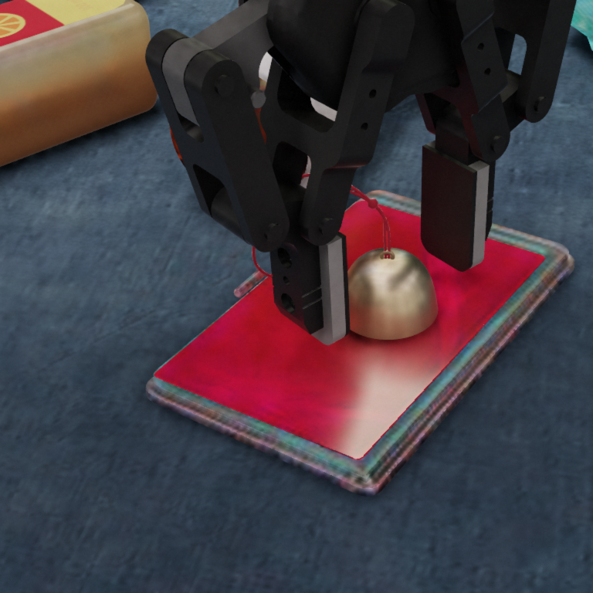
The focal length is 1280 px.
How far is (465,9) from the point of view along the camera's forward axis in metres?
0.331

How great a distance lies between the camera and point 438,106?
38.3 centimetres

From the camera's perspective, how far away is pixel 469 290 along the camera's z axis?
40.8 cm

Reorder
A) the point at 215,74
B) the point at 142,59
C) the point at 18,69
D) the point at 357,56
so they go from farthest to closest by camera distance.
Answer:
the point at 142,59 → the point at 18,69 → the point at 357,56 → the point at 215,74

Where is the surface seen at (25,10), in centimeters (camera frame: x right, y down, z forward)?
(-10.7, -11.3, 50.3)

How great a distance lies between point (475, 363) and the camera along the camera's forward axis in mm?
383

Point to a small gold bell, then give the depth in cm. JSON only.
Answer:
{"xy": [383, 300], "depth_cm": 38.1}

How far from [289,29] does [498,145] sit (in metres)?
0.093

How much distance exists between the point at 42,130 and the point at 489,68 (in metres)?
0.212

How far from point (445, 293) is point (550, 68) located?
78mm

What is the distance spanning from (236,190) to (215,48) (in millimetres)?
36

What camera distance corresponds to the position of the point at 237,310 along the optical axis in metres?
0.406

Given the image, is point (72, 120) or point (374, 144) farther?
point (72, 120)

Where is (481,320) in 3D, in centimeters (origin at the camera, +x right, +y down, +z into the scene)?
(5.7, 0.8, 39.5)

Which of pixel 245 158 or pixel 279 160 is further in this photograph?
pixel 279 160

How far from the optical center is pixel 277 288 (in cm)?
36.9

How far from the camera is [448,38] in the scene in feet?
1.121

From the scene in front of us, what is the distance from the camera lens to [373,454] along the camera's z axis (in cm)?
34.9
